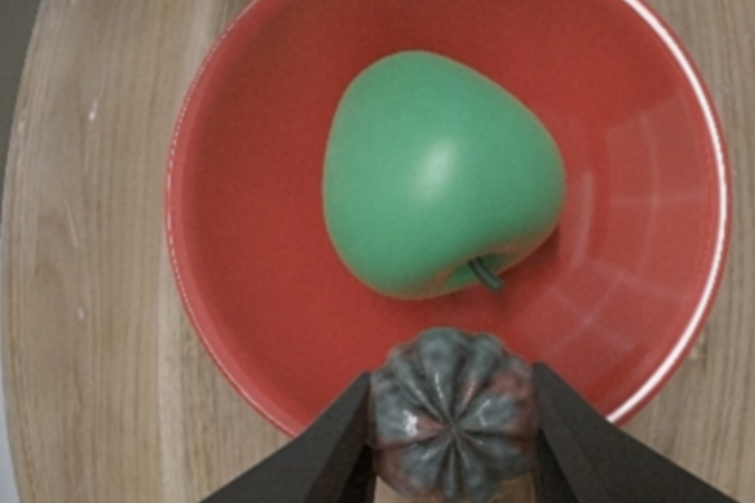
Relative to the camera, the green apple at <455, 220> sits at a depth of 11.3 cm.
The scene depth at the small ribbed ball at <421, 425> is 9.6 cm.
The true width of the green apple at <455, 220> is 6.2 cm.
From the small ribbed ball at <421, 425> to the green apple at <455, 220> it is 4.5 cm.
